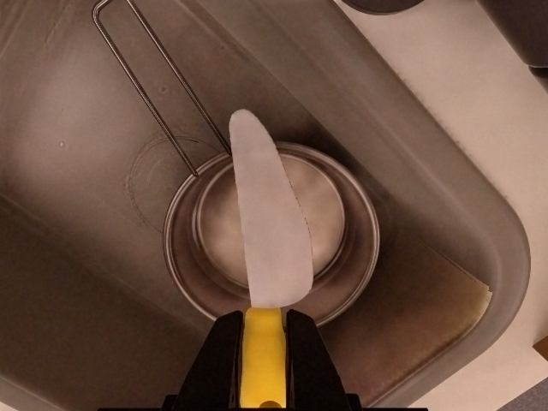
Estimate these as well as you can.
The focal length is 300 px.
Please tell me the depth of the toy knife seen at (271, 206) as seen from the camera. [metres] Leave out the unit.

0.112

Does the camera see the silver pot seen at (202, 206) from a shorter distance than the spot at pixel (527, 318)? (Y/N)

N

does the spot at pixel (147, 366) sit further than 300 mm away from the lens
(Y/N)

N

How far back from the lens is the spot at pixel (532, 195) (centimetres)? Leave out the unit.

9.8

